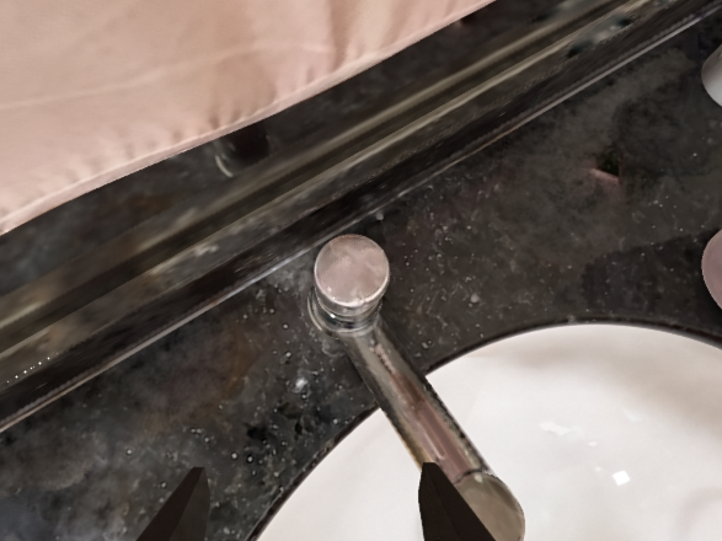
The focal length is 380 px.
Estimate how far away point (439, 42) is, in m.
0.160
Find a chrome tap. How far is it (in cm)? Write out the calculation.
Location: (364, 263)
Edges: (351, 233), (351, 315)
Size in the image = 315 − 233 = 82 px
Physical size ≈ 3.4 cm
Distance = focal length × physical size ÷ size in the image = 380 × 3.4 ÷ 82 = 15.8 cm
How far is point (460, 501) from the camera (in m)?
0.081
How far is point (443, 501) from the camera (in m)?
0.081
